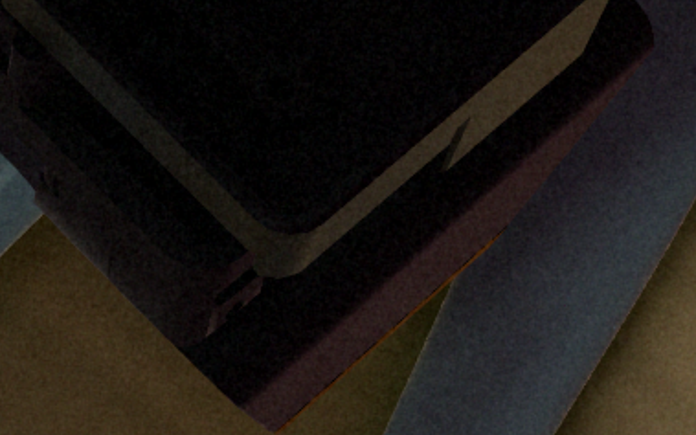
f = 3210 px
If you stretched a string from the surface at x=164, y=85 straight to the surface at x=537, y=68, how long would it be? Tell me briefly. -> Best guess: 3.4 cm.
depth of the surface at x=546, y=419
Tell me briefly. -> 37.2 cm.
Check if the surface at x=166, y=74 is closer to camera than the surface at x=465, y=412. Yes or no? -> Yes.
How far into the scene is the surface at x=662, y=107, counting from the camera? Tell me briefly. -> That's 39.3 cm.
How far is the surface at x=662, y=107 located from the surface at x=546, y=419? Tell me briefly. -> It's about 4.6 cm.
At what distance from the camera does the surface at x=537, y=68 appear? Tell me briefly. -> I'd estimate 28.3 cm.
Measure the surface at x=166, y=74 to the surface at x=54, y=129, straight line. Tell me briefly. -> Just about 1.5 cm.
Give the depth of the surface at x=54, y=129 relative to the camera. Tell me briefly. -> It's about 28.1 cm away.
